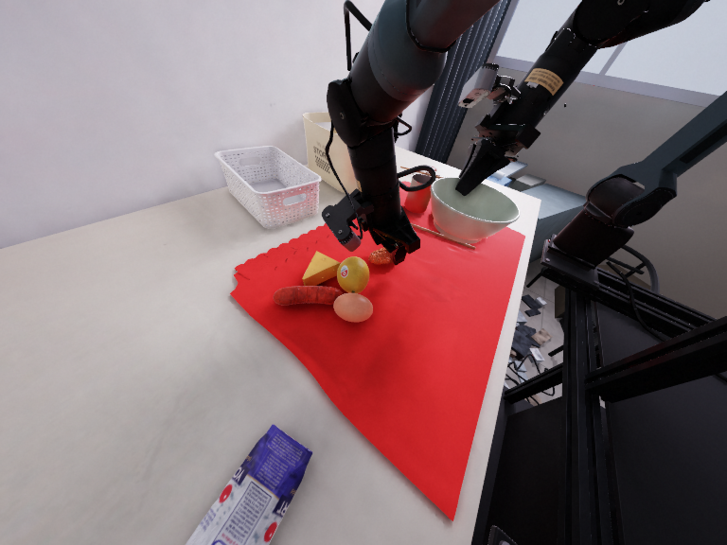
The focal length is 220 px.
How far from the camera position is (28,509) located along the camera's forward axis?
0.563ft

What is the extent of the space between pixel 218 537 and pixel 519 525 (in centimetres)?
65.6

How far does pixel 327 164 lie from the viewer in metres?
0.60

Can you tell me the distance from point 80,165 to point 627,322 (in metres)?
1.03

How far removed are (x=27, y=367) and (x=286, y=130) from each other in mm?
640

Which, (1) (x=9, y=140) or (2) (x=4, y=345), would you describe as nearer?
(2) (x=4, y=345)

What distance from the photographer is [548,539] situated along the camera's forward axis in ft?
1.32

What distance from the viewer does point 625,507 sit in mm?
234

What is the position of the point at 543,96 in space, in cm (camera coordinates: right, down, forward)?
(23.7, -23.1, 28.6)

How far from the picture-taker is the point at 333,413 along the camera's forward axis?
246mm

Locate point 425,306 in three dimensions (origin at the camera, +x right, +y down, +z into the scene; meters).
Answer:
(0.106, 0.057, 0.371)

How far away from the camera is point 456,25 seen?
0.401 feet

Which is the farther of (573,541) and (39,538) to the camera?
(573,541)

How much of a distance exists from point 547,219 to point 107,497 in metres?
1.75

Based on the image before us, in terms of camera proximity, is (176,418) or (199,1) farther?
(199,1)

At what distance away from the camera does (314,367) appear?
0.27m

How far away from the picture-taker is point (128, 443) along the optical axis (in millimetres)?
206
